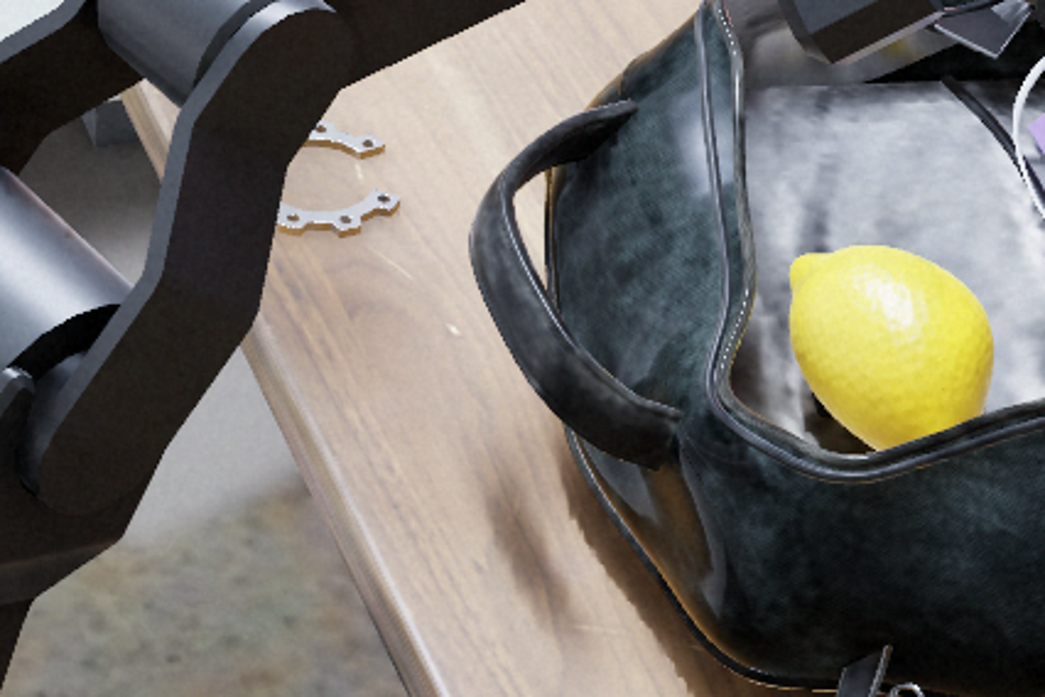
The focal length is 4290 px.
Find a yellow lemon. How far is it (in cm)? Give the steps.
Position in the image: (881, 366)
Opposite edges: (797, 365), (986, 311)
Apparent size = √((986 − 797)² + (365 − 311)²) = 197 px
Actual size ≈ 6.4 cm
Depth = focal length × actual size / apparent size = 4290 × 6.4 / 197 = 139.4 cm
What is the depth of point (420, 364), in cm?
148.7
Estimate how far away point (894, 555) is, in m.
1.323
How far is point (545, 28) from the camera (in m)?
1.652
